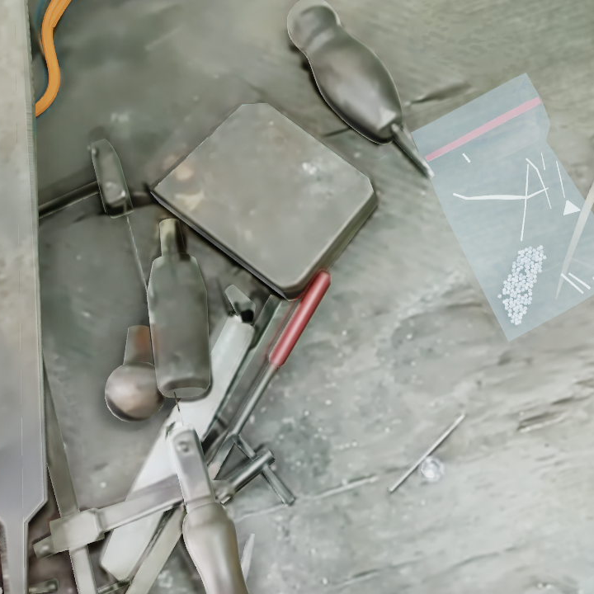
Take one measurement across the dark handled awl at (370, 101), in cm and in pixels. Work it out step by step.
Physical span ≈ 10.2 cm
Endpoints: (292, 7), (434, 178)
Apparent span = √((434 - 292)² + (178 - 7)²) = 222 px
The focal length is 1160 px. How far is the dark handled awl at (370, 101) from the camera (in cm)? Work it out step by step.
Distance from the camera = focal length · physical span / apparent span = 1160 · 10.2 / 222 = 53.3 cm
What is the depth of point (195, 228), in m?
0.511
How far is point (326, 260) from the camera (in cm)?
49.8
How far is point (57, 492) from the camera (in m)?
0.486
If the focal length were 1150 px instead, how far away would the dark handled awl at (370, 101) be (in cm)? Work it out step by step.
Distance from the camera = focal length · physical span / apparent span = 1150 · 10.2 / 222 = 52.8 cm
